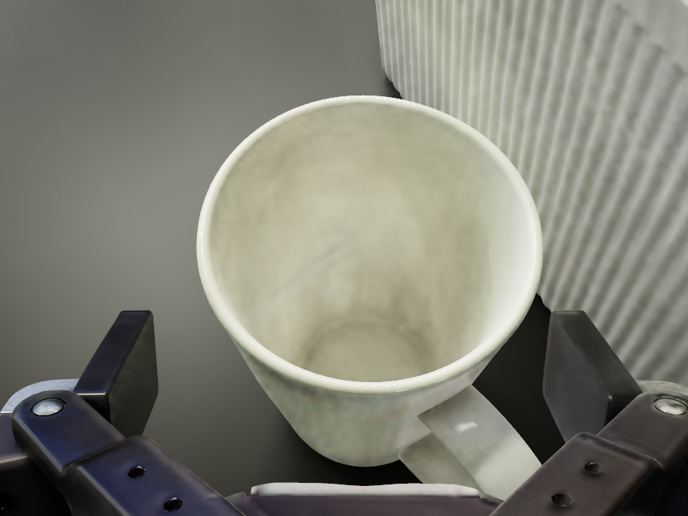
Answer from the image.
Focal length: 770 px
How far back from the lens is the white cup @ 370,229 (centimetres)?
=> The white cup @ 370,229 sits about 24.9 centimetres away.
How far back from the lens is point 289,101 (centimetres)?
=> Point 289,101 sits about 34.7 centimetres away.
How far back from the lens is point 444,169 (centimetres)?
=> Point 444,169 sits about 21.2 centimetres away.
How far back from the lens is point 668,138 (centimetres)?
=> Point 668,138 sits about 17.0 centimetres away.
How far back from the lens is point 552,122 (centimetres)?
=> Point 552,122 sits about 21.7 centimetres away.
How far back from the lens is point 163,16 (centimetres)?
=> Point 163,16 sits about 37.5 centimetres away.
